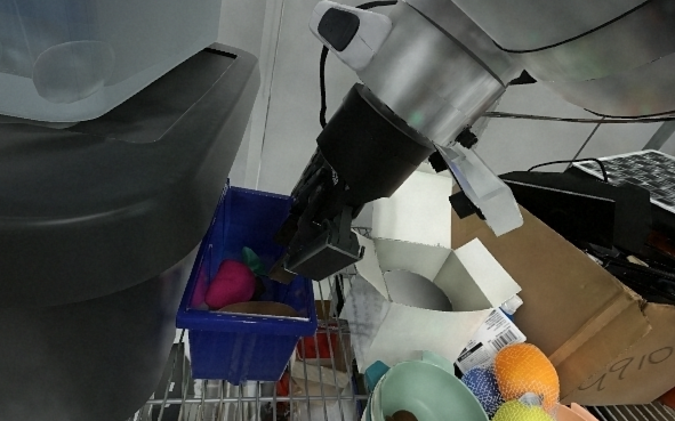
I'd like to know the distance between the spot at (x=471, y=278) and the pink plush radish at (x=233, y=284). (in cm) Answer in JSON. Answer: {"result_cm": 32.5}
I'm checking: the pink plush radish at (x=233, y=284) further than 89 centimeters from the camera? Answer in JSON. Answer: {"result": false}
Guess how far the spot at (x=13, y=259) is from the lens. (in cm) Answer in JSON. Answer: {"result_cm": 11.9}
